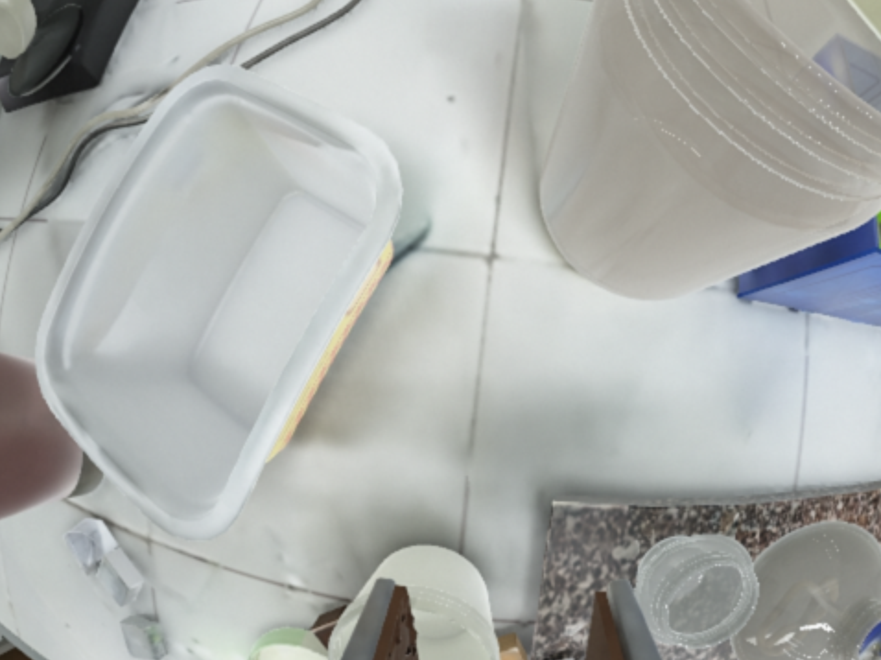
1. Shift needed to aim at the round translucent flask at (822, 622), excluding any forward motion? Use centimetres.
Right: 11.8 cm; down: 5.8 cm.
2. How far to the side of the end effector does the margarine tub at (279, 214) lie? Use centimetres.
Left: 10.1 cm.
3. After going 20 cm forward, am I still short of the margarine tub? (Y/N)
N.
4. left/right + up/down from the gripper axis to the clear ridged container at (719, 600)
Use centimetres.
Right: 8.7 cm; down: 6.4 cm.
